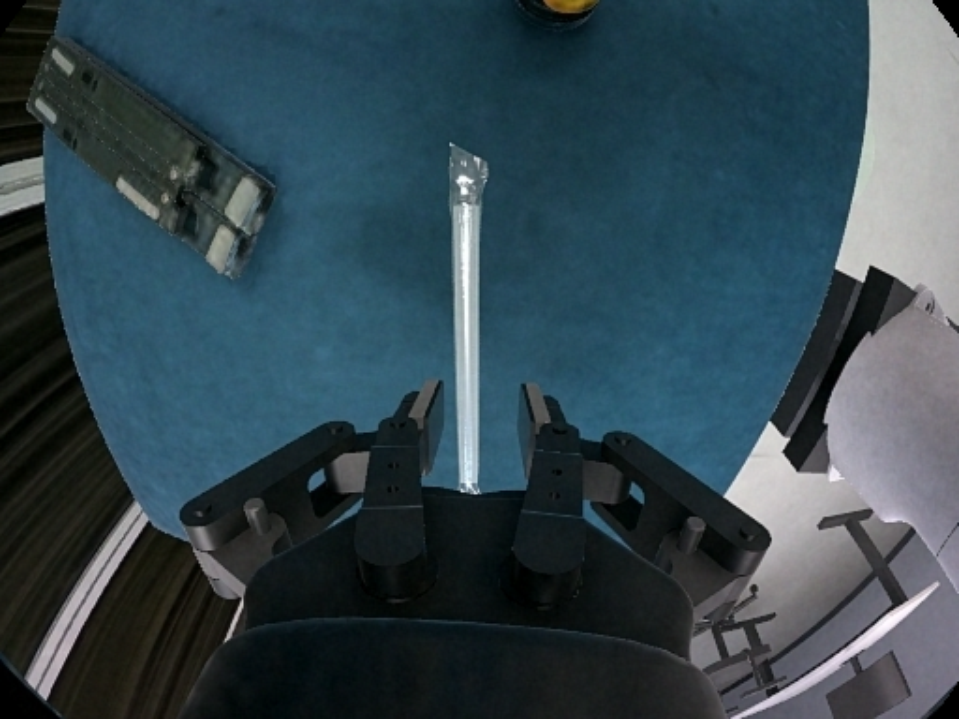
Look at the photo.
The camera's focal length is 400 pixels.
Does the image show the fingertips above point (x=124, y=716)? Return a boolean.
True.

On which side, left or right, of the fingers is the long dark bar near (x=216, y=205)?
Left.

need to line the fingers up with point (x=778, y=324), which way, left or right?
It's right for point (x=778, y=324).

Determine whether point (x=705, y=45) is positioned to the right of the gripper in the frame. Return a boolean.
true

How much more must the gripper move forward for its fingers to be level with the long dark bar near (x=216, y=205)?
Around 4.3 centimetres forward.

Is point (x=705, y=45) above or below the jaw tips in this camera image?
Point (x=705, y=45) appears above the jaw tips in the camera image.

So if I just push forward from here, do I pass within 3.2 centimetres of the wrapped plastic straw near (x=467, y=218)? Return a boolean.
false

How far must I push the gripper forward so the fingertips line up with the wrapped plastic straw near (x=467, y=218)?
Roughly 4.6 centimetres ahead of the tips.

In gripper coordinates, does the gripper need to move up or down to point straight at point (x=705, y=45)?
It's up.

